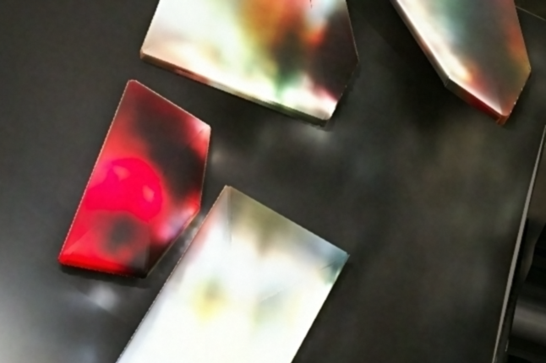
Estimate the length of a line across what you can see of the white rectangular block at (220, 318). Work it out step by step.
Real size ≈ 3.7 cm
Opposite edges: (164, 284), (290, 362)
Size in the image = √((290 − 164)² + (362 − 284)²) = 148 px
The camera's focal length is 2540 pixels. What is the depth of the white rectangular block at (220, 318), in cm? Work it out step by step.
Depth = focal length × real size ÷ size in the image = 2540 × 3.7 ÷ 148 = 63.5 cm
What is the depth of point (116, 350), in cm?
61.5
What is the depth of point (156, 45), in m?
0.674
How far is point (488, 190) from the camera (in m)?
0.674
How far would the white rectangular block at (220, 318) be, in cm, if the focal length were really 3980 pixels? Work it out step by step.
Depth = focal length × real size ÷ size in the image = 3980 × 3.7 ÷ 148 = 99.5 cm
